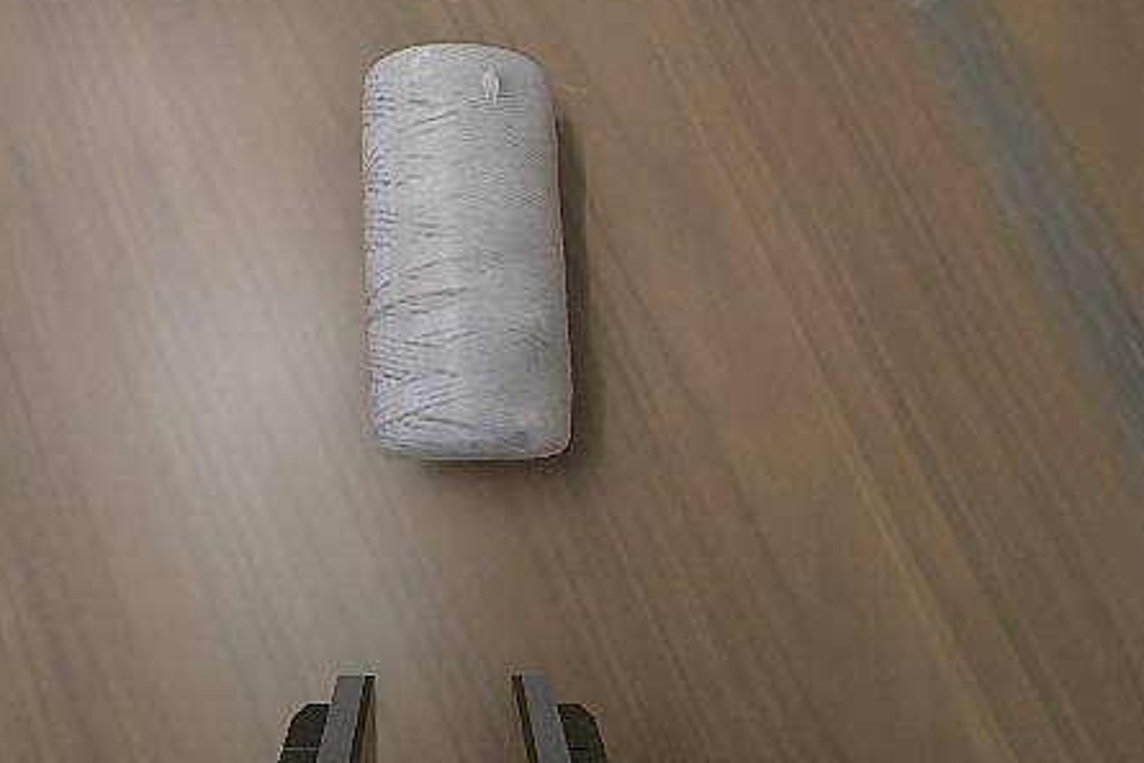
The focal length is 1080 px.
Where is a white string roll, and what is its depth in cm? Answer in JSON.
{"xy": [438, 106], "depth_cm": 25.2}
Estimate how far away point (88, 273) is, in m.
0.303
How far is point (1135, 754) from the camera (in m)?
0.269
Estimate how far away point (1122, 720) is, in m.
0.271
